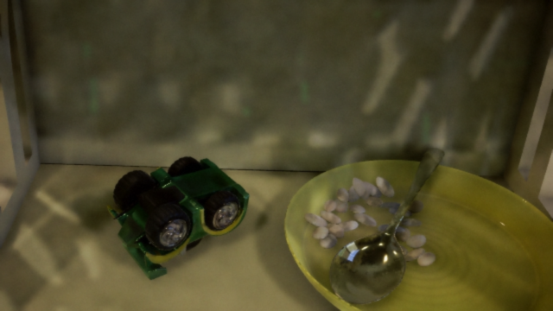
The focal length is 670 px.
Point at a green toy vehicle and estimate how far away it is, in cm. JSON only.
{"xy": [189, 186], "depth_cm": 42.7}
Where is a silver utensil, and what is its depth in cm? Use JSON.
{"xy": [355, 268], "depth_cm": 42.3}
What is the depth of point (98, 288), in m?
0.401
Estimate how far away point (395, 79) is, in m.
0.499
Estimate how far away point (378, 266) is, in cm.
42.6
